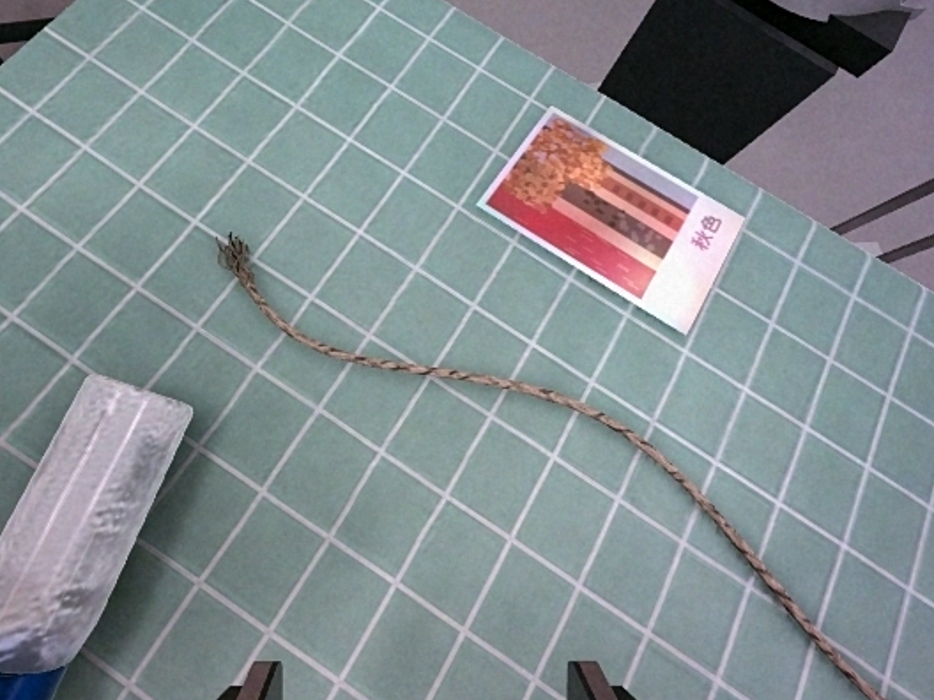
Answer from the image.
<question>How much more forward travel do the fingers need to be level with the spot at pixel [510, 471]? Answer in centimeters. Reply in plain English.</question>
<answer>Along where the gripper points, the separation between its tips and the spot at pixel [510, 471] is 11.9 cm.</answer>
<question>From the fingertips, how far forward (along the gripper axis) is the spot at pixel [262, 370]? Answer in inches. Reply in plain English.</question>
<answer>To be level with the spot at pixel [262, 370], the gripper must still advance 4.7 in.</answer>
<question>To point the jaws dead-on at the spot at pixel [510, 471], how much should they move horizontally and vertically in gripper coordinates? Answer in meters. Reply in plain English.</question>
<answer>To line the gripper up with the spot at pixel [510, 471] in its own frame, it should move 0.048 m right and 0.017 m up.</answer>
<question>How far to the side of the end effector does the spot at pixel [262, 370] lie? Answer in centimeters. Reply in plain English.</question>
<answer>The arm's lateral step to align the jaws with the spot at pixel [262, 370] is 7.9 cm left.</answer>
